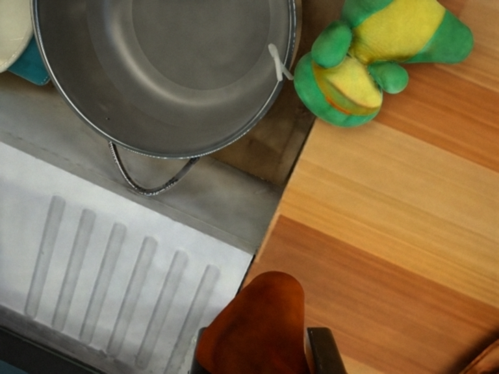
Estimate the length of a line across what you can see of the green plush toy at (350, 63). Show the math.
Physical size ≈ 6.2 cm
Endpoints: (298, 94), (446, 9)
Size in pixels = sqrt((446 - 298)^2 + (94 - 9)^2) = 171 px
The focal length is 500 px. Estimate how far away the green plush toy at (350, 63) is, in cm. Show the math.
Depth = focal length * physical size / size in pixels = 500 * 6.2 / 171 = 18.1 cm
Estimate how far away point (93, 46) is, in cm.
29.0
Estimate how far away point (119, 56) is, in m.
0.302
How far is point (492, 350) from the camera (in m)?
0.239
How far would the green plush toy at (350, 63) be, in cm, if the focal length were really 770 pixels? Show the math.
Depth = focal length * physical size / size in pixels = 770 * 6.2 / 171 = 27.9 cm
